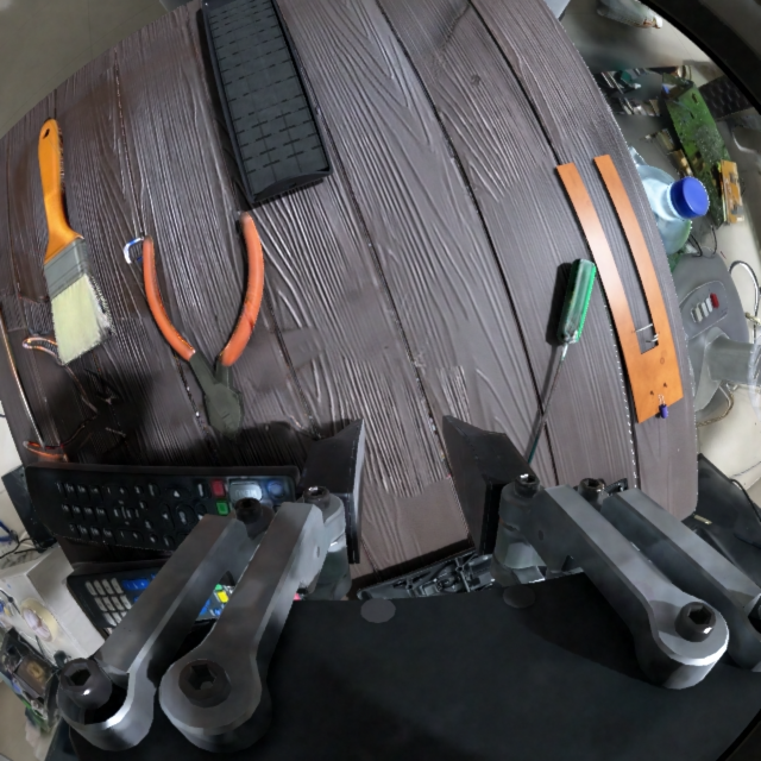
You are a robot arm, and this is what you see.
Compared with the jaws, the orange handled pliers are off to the left.
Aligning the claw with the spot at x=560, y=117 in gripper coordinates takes 9 cm right and 15 cm up.
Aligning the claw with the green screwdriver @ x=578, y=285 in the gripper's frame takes 9 cm right and 5 cm up.
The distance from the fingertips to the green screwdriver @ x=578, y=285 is 11 cm.
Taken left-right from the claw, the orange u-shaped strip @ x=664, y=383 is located 16 cm right.
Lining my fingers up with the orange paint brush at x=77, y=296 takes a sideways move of 18 cm left.
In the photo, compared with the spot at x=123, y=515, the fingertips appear higher.
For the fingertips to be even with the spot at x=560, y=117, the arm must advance 7 cm.
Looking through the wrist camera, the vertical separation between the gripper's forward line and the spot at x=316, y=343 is 2 cm up.
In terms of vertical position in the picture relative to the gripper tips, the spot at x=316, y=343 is further up.
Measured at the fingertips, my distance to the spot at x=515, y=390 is 8 cm.
